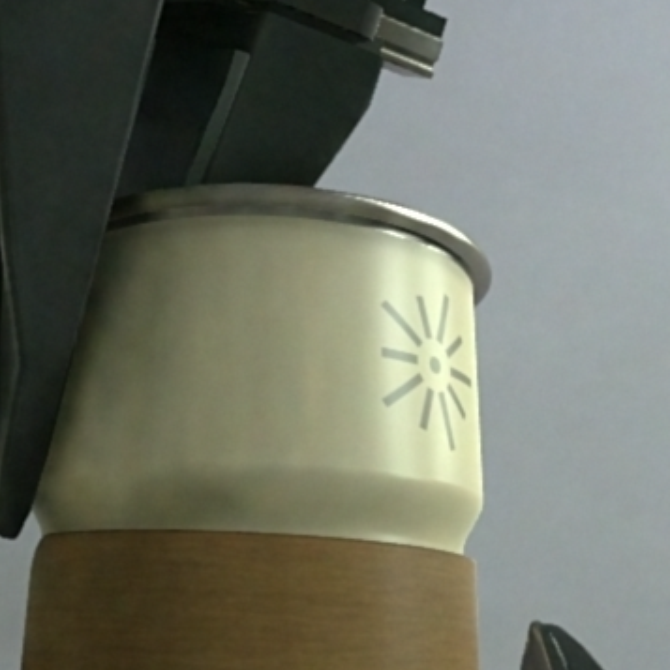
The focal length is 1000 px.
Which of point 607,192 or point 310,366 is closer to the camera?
point 310,366

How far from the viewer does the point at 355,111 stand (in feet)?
0.485

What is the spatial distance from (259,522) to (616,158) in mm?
585

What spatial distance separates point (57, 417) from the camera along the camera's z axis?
5.49 inches

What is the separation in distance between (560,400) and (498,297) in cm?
7.8

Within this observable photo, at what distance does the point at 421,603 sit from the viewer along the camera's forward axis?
0.440 feet

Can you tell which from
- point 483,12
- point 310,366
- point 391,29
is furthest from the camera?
point 483,12

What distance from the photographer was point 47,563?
13.7cm

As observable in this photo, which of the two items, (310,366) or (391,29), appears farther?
(391,29)

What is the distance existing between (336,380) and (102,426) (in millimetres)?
32

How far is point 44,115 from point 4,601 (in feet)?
1.675

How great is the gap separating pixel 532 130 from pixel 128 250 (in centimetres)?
54.5

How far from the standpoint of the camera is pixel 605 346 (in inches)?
26.11

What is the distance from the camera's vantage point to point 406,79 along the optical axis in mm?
626

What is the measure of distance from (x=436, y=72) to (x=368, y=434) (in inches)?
20.98

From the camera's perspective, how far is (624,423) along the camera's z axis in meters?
0.667

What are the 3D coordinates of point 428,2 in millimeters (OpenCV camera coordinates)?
(61, -213, 628)

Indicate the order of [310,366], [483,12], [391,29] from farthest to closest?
1. [483,12]
2. [391,29]
3. [310,366]

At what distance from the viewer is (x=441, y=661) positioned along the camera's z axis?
0.444 feet

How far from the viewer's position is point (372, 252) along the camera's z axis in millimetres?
141

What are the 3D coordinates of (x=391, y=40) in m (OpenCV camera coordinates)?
(0.009, -0.046, 0.154)

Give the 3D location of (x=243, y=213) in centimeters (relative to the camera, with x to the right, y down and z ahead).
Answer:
(-1.3, -1.7, 13.7)
